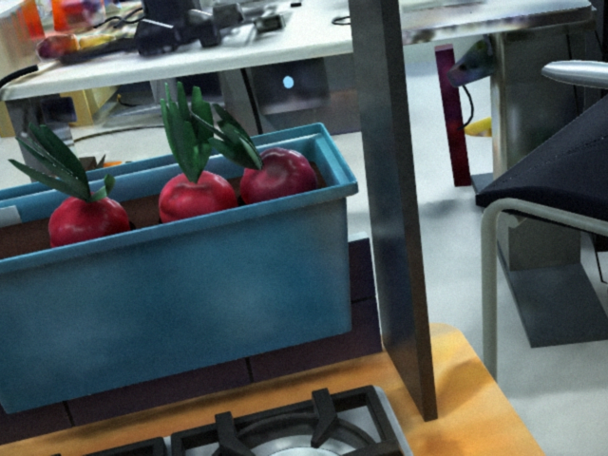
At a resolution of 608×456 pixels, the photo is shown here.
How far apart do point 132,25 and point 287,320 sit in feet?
4.229

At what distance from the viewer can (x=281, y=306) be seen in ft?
1.682

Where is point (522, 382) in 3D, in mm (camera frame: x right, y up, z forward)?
(383, -270, 1397)

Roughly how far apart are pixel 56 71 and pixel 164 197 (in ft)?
3.351

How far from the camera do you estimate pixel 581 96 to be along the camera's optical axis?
4.844ft

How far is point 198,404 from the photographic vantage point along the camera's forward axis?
1.864 ft

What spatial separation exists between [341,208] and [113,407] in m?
0.226

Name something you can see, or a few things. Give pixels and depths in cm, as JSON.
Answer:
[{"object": "radish", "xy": [66, 225], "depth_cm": 47.4}]

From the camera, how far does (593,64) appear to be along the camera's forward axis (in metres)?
0.851

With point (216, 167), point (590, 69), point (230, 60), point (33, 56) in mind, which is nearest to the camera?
point (216, 167)

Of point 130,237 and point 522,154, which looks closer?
point 130,237

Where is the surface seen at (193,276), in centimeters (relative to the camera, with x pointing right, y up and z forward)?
(-6.7, -3.0, 48.5)

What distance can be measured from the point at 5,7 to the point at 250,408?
1111 millimetres

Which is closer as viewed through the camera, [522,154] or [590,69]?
[590,69]

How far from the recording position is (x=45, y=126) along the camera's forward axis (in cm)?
43.0

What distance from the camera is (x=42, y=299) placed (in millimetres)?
469

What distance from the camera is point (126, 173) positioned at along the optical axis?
53.7 centimetres

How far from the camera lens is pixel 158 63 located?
1365 millimetres
